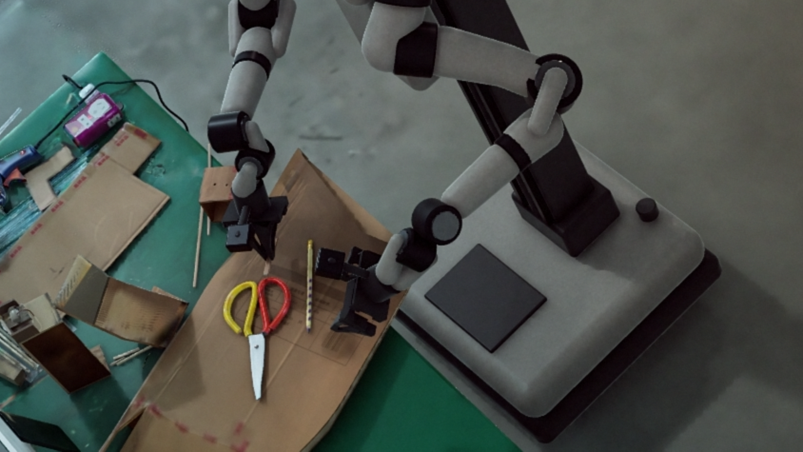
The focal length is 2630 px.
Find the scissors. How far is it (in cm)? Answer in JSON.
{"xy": [258, 355], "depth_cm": 436.1}
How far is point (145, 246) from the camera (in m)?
4.65
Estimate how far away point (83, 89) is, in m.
4.86
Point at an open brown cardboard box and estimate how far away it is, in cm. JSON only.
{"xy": [153, 327], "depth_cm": 445.1}
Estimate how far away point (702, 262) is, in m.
4.96
